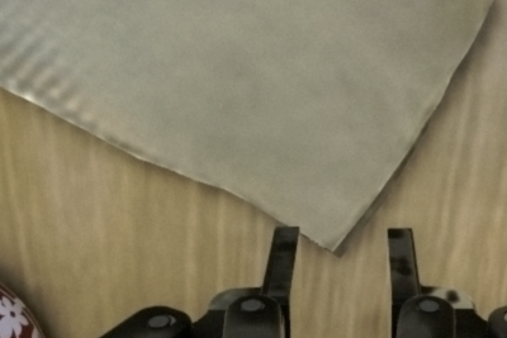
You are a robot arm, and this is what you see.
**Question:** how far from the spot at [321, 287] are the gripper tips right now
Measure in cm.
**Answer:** About 7.1 cm.

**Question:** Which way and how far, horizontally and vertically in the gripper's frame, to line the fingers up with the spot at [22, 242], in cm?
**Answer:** Left by 11.6 cm, down by 2.5 cm.

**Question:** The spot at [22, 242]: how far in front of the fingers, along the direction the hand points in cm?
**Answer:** About 6.0 cm.

